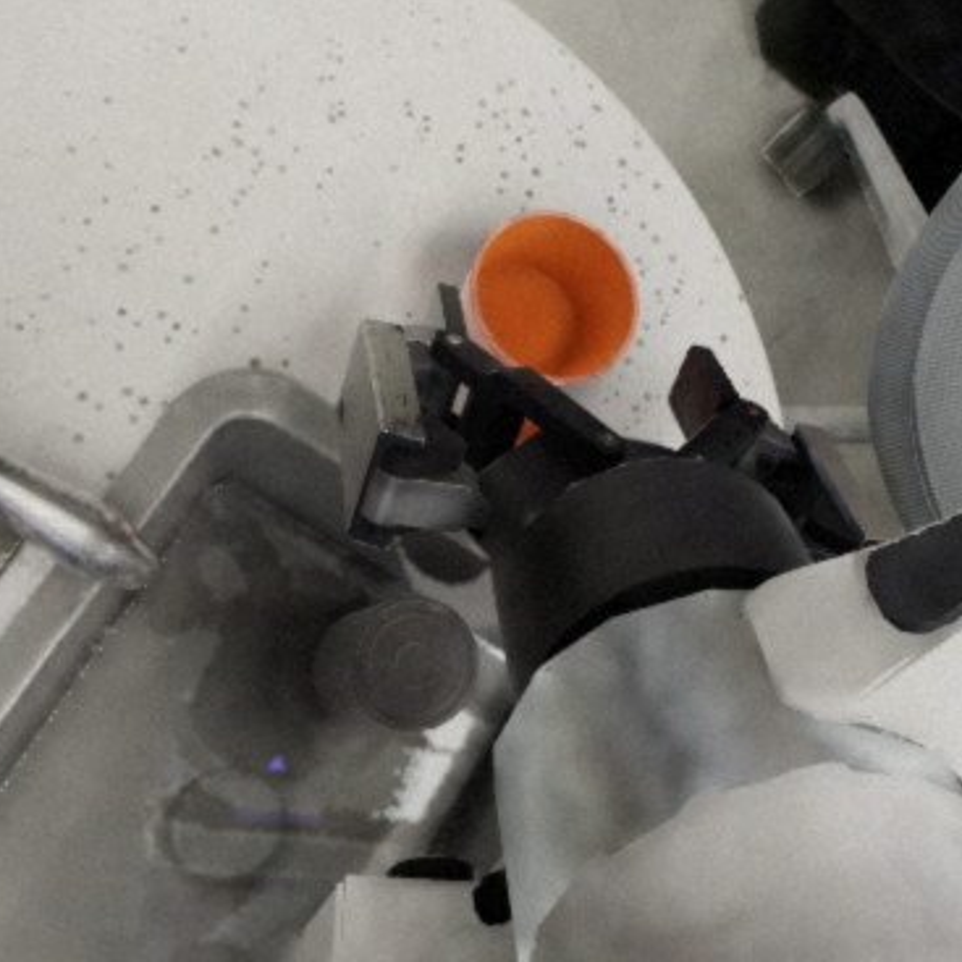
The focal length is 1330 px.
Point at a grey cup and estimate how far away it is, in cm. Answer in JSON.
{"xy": [360, 674], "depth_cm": 42.4}
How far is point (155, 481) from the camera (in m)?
0.404
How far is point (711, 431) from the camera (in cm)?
35.6
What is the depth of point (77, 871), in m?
0.432
